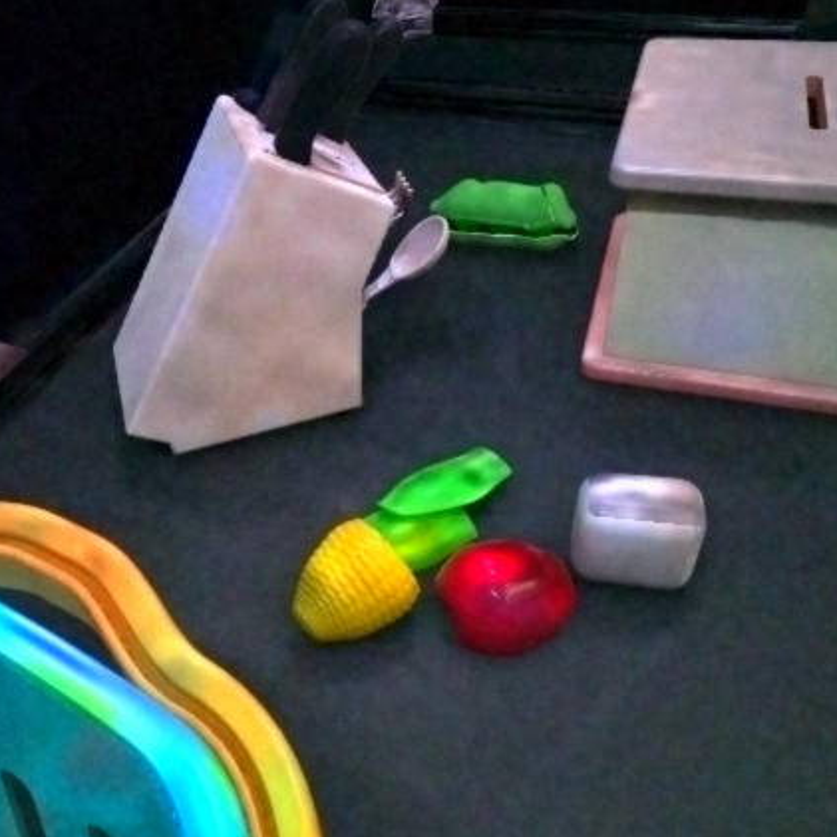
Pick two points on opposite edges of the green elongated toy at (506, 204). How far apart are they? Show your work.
Real size ≈ 7.8 cm
Opposite edges: (433, 201), (570, 208)
Size in pixels = √((570 − 433)² + (208 − 201)²) = 137 px
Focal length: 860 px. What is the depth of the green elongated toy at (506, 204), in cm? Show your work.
Distance from the camera = focal length × real size / size in pixels = 860 × 7.8 / 137 = 49.0 cm
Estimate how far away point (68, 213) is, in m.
0.468
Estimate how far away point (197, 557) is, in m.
0.353
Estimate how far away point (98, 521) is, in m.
0.374
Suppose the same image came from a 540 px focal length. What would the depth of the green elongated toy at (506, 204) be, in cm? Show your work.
Distance from the camera = focal length × real size / size in pixels = 540 × 7.8 / 137 = 30.7 cm
